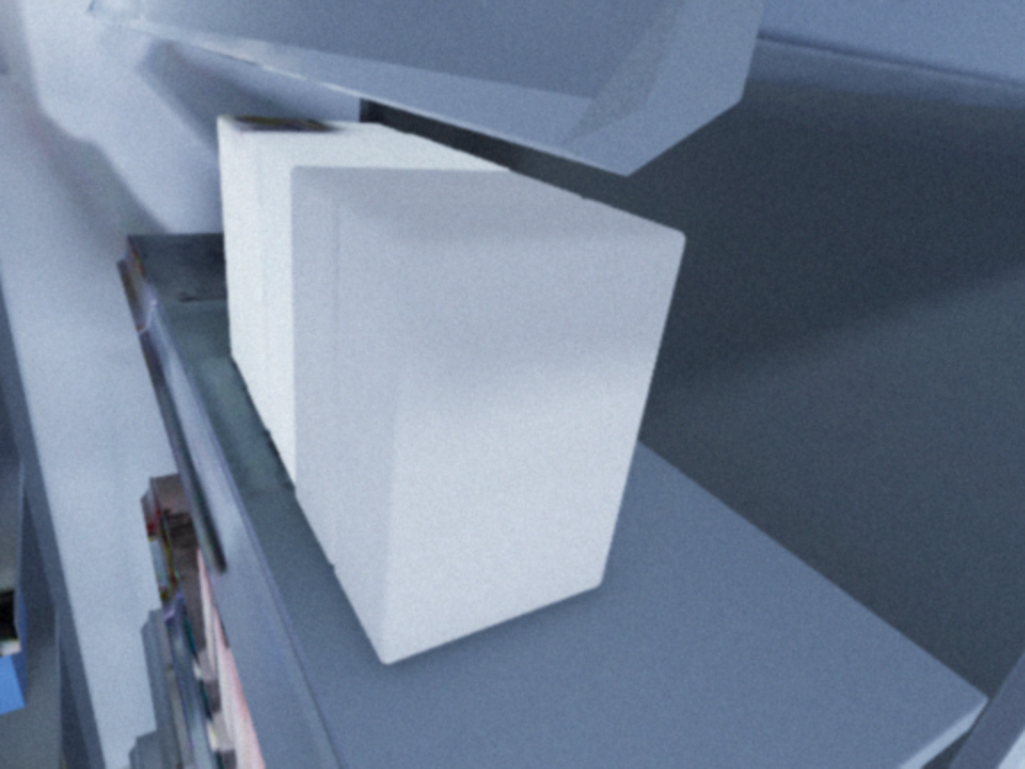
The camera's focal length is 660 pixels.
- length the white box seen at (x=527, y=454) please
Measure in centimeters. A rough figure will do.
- Approximately 20 cm
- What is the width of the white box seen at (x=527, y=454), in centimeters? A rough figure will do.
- Approximately 14 cm
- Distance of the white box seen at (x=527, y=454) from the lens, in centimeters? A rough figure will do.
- Approximately 29 cm
